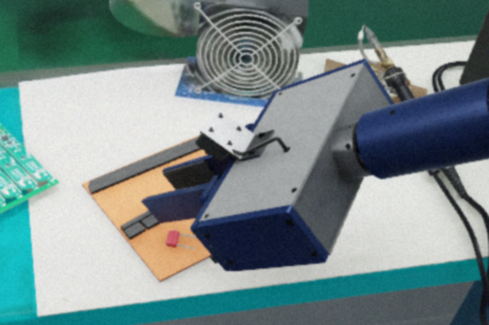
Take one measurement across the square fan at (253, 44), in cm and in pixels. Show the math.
Physical span ≈ 10.5 cm
Opposite edges: (197, 40), (300, 49)
Span in the image = √((300 - 197)² + (49 - 40)²) = 103 px
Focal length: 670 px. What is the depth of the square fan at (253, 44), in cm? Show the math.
Distance from the camera = focal length · physical span / span in the image = 670 · 10.5 / 103 = 68.3 cm
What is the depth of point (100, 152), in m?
0.668
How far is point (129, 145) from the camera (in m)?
0.677
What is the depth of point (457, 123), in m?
0.361
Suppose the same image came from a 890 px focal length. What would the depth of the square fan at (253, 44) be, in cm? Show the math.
Distance from the camera = focal length · physical span / span in the image = 890 · 10.5 / 103 = 90.7 cm
